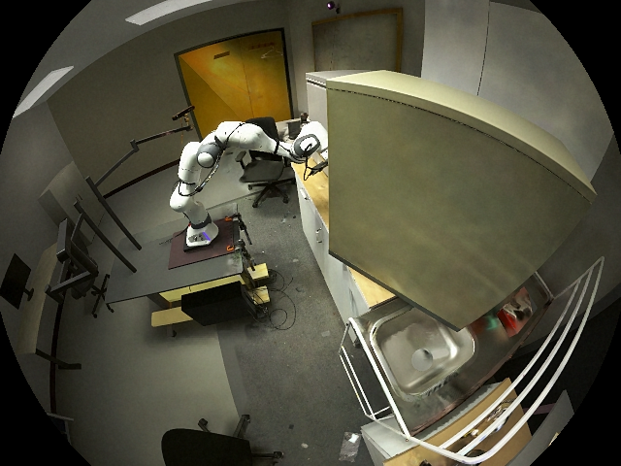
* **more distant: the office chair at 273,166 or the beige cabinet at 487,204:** office chair
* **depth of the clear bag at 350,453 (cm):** 97
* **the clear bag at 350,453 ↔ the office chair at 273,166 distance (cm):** 282
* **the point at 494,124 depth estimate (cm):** 29
